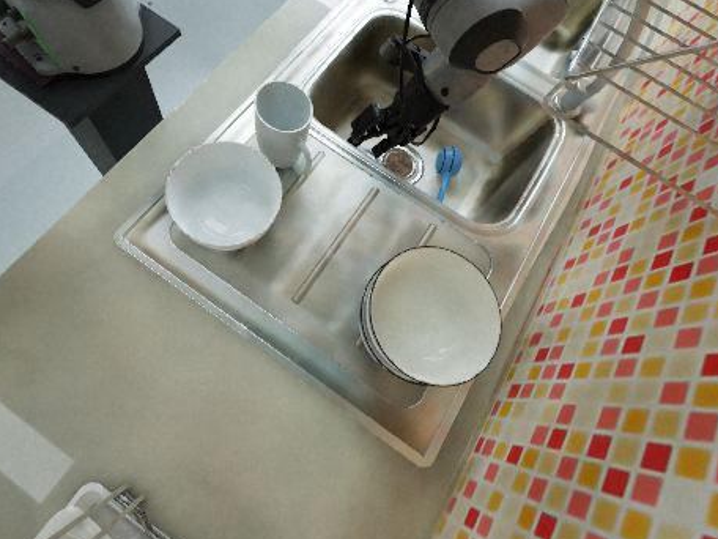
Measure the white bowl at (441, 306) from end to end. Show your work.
Actual span ≈ 15.3 cm
Edge pixels: (373, 285), (497, 347)
Span in pixels = sqrt((497 - 373)^2 + (347 - 285)^2) = 139 px
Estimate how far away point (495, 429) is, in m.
0.472
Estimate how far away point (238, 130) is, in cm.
60.1
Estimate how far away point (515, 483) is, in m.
0.387
